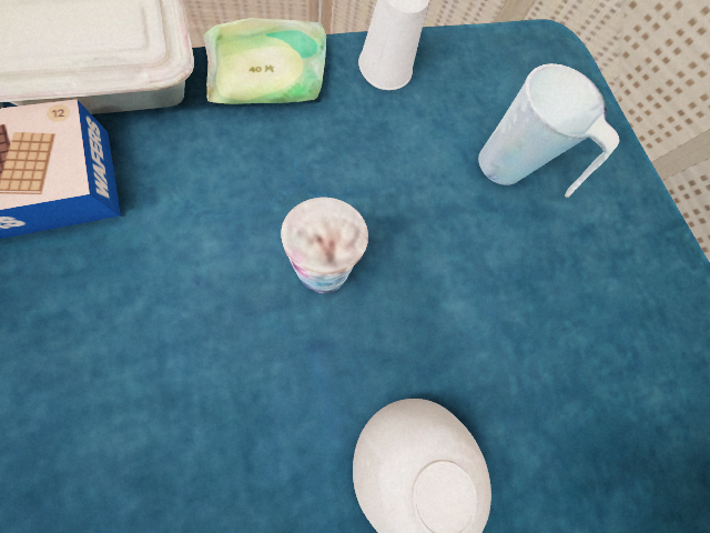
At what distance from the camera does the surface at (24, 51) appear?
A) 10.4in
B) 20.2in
A
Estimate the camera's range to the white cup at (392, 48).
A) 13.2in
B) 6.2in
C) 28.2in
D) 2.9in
A
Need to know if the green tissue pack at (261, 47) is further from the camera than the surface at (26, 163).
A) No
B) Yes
B
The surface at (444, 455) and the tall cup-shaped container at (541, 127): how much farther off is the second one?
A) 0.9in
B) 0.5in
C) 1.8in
C
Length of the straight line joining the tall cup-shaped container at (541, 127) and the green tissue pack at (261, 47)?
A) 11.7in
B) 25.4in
A
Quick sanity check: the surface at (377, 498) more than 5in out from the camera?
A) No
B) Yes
B
